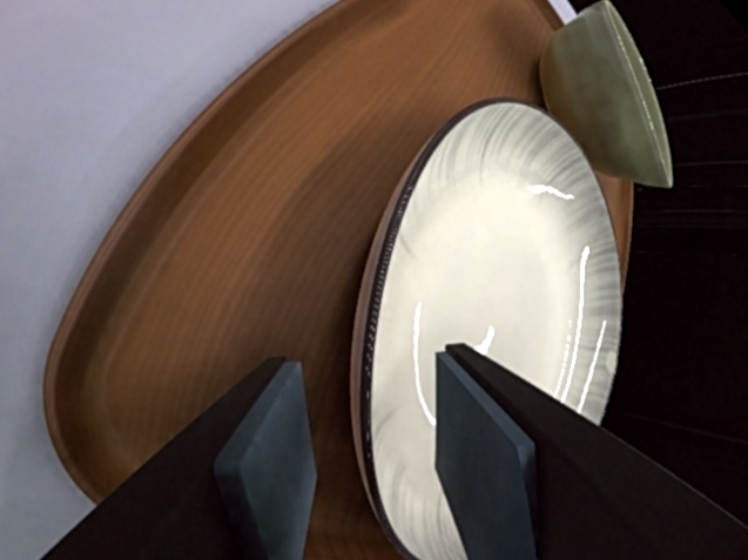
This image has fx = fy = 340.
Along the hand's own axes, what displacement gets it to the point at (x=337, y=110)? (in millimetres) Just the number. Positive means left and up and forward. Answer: 9, 80, 32
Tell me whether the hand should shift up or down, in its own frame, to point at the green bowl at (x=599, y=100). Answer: up
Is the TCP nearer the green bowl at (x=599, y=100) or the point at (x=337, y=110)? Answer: point at (x=337, y=110)
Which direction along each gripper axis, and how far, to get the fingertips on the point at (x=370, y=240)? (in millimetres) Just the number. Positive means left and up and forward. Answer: -1, 40, 36
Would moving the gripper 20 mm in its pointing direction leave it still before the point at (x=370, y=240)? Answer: yep
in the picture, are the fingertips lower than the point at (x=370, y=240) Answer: yep
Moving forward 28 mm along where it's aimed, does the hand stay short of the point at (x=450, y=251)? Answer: yep
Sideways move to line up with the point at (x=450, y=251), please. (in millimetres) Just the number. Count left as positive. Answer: -28
